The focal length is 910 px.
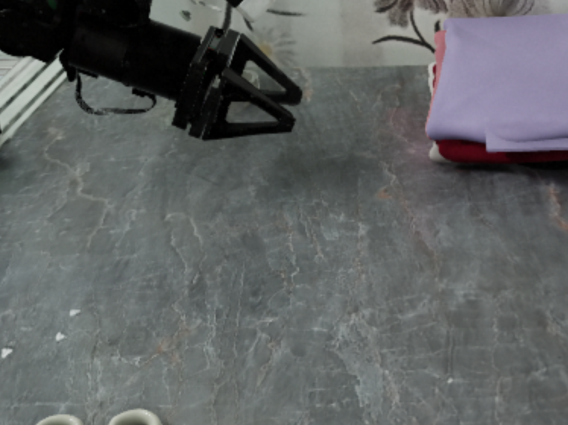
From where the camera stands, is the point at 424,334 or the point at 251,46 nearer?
the point at 424,334

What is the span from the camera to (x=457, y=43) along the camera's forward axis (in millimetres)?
935

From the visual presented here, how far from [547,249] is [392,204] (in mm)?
147

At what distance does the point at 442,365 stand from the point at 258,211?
258 millimetres

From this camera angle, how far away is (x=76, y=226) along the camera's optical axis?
0.849m

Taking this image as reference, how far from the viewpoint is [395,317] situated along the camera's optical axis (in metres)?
0.686

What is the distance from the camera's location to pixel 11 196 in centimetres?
91.2

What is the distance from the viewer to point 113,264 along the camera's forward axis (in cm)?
79.0

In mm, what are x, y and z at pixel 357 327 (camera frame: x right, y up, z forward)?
(55, -85, 683)

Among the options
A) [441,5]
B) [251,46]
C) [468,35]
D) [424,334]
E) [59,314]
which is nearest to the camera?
[424,334]

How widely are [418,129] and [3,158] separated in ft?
1.451

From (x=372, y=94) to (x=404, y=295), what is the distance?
35.6cm

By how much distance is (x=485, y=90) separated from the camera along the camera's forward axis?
85.0 centimetres

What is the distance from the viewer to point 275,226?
80.8 cm

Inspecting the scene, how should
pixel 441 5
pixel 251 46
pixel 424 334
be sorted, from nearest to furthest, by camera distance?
pixel 424 334, pixel 251 46, pixel 441 5

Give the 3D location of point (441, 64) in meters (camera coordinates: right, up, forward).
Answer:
(0.167, 0.157, 0.952)

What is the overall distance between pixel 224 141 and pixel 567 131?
353mm

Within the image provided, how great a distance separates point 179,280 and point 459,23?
45.2 cm

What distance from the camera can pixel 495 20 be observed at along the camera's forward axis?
990 mm

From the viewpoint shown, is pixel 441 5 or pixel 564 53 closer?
pixel 564 53

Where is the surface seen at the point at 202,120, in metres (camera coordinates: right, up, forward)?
(-0.070, 0.080, 0.786)

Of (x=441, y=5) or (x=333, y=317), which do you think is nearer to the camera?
(x=333, y=317)

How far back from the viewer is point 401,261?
0.743m
